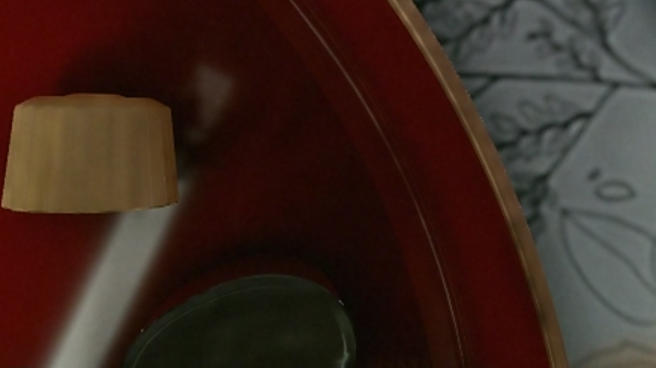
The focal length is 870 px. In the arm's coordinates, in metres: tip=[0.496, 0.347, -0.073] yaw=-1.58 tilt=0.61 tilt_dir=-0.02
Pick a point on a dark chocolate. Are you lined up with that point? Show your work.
Dark chocolate: at (261, 367)
Spot straight below the gripper: (251, 298)
Offset right in the picture ≈ 0.001 m
Offset up in the picture ≈ -0.011 m
Picture right, in the arm's axes = (cos(yaw), sin(yaw)) = (cos(-1.58), sin(-1.58)) = (-0.009, -1.000)
Picture up, in the arm's axes = (-sin(yaw), cos(yaw)) = (1.000, -0.009)
Move = offset right * picture right + offset up * picture up = 0.001 * (-0.009, -1.000) + (-0.011) * (1.000, -0.009) = (-0.011, -0.001) m
New position = tip + move = (0.496, 0.347) + (-0.011, -0.001) = (0.485, 0.346) m
Distance to move = sqrt((-0.011)^2 + (-0.001)^2) = 0.011 m
Lined up (within 0.02 m)? 0.011 < 0.02, so yes
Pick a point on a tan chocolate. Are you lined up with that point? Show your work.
Tan chocolate: at (45, 147)
Spot straight below the gripper: (251, 298)
Offset right in the picture ≈ -0.028 m
Offset up in the picture ≈ 0.023 m
Picture right, in the arm's axes = (cos(yaw), sin(yaw)) = (cos(-1.58), sin(-1.58)) = (-0.009, -1.000)
Picture up, in the arm's axes = (-sin(yaw), cos(yaw)) = (1.000, -0.009)
Move = offset right * picture right + offset up * picture up = -0.028 * (-0.009, -1.000) + 0.023 * (1.000, -0.009) = (0.023, 0.028) m
New position = tip + move = (0.496, 0.347) + (0.023, 0.028) = (0.519, 0.375) m
Distance to move = sqrt(0.023^2 + 0.028^2) = 0.036 m
Lined up (within 0.02 m)? 0.036 >= 0.02, so no
